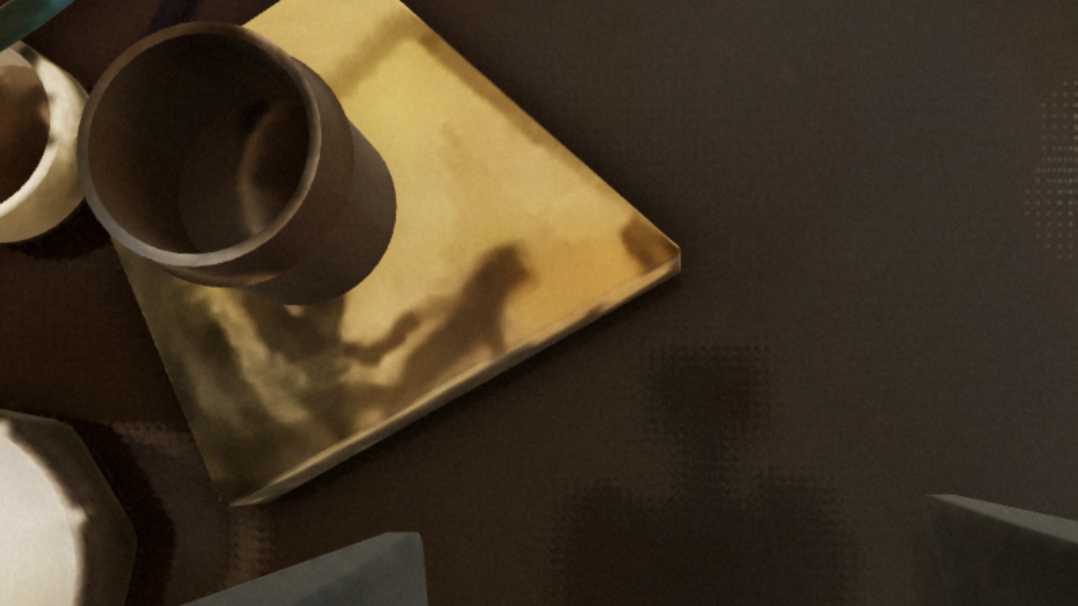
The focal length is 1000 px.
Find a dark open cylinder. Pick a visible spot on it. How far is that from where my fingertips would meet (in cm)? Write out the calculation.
Where the fingertips would meet: pixel (668, 585), depth ≈ 8.1 cm
Dark open cylinder: pixel (218, 105), depth ≈ 14.6 cm
Forward = object depth - fingertip depth = 14.6 - 8.1 = 6.5 cm
Right of the fingertips ≈ -6.3 cm
Down from the fingertips ≈ -5.6 cm
Straight-line distance = √(forward² + right² + down²) = √(6.5² + (-6.3)² + (-5.6)²) = 10.6 cm
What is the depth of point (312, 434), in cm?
15.8
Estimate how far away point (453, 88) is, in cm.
16.2
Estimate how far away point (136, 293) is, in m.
0.16
